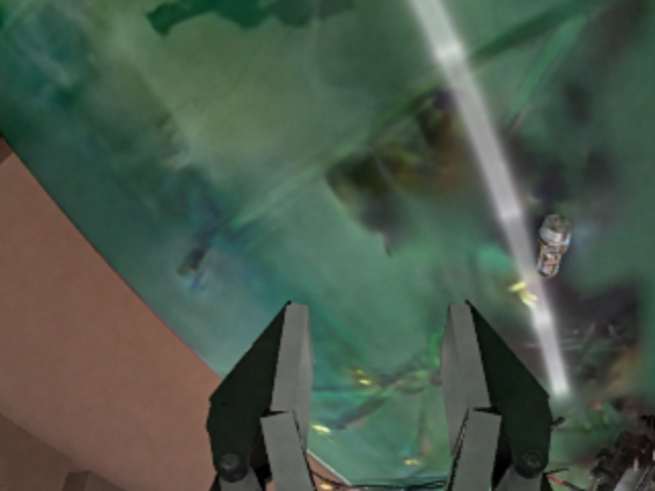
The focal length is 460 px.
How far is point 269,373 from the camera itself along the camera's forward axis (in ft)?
0.383

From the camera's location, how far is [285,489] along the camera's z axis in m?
0.090

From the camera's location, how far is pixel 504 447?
107 millimetres

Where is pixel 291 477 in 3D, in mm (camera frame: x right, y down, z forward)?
(-9, 51, 93)

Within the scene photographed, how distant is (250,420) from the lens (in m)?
0.106

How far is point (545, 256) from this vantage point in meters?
0.191

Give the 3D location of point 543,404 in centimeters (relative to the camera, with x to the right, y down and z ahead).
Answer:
(5.4, 3.9, 10.3)

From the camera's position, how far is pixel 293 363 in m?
0.119

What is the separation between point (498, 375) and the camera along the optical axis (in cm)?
11.1

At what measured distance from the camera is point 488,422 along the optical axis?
100mm
